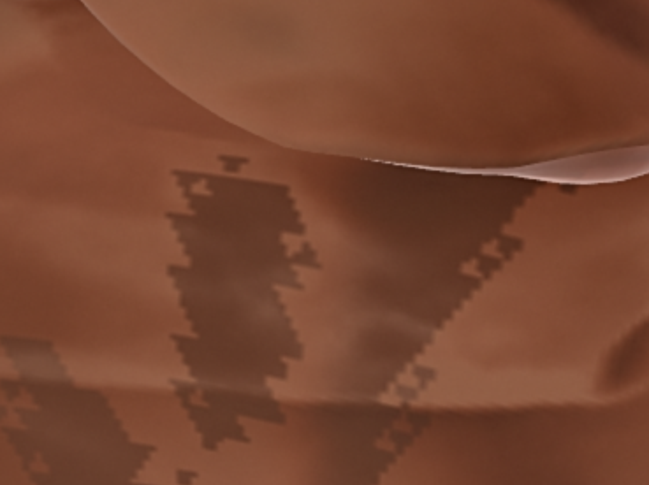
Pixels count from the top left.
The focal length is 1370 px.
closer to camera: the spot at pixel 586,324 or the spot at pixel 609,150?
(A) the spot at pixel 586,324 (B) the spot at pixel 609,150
(B) the spot at pixel 609,150
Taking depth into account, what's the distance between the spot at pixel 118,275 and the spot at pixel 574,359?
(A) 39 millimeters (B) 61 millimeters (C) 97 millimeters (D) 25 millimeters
(C) 97 millimeters
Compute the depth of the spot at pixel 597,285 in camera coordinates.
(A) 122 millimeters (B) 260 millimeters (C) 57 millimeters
(B) 260 millimeters
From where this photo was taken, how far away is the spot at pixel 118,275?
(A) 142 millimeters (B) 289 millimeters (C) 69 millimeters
(B) 289 millimeters
